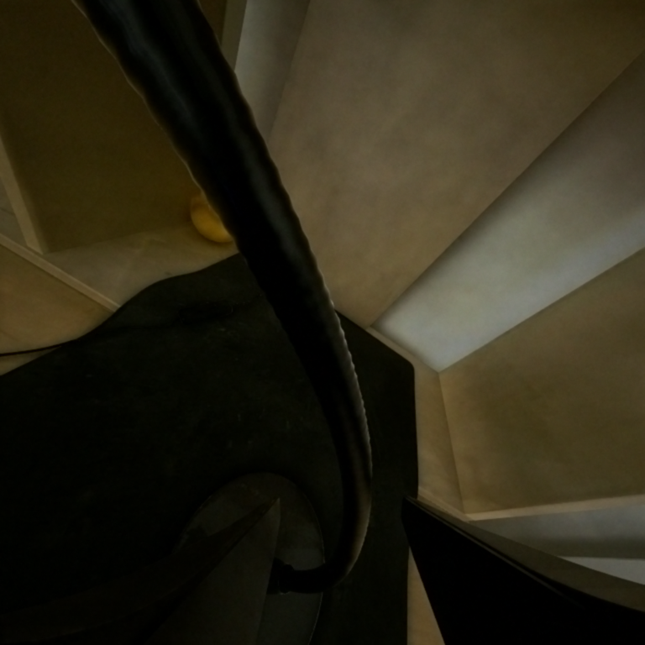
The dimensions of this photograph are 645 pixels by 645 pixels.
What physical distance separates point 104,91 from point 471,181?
395mm

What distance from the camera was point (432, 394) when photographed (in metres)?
0.417

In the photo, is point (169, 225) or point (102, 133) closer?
point (102, 133)

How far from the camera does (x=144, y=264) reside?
0.287 m

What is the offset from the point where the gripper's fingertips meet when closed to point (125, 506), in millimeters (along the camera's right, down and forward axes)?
(-153, 58, 69)

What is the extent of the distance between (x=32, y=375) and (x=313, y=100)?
40.6 centimetres

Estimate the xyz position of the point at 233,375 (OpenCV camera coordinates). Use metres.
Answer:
(-0.100, 0.060, 0.246)

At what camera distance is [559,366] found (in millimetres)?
284

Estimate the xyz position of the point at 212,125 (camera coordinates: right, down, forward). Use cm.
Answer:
(-0.8, -1.4, 1.6)

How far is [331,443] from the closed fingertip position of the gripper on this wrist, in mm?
173

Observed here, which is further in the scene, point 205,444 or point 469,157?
point 469,157

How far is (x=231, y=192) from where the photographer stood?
1.8cm

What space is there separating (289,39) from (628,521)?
0.982m

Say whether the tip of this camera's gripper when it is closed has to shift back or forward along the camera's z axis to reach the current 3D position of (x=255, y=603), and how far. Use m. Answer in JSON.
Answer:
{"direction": "back", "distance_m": 0.030}

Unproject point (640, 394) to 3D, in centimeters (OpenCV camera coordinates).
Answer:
(30.9, 7.0, 21.2)

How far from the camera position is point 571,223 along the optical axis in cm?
31.1

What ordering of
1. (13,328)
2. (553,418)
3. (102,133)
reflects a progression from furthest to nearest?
(553,418), (102,133), (13,328)

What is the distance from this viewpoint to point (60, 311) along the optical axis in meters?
0.222

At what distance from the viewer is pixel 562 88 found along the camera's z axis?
217mm

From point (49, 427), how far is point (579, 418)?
497 millimetres

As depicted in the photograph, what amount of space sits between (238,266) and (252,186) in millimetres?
389

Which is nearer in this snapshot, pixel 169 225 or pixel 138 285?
pixel 138 285

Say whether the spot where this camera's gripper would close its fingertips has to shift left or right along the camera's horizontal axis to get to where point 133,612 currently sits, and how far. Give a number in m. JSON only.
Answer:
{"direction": "left", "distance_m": 0.030}

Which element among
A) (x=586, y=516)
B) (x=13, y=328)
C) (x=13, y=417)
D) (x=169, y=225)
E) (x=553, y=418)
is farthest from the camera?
(x=586, y=516)

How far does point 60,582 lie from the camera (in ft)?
0.429

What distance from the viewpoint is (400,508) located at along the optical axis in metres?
0.251

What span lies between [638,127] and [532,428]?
1.217 feet
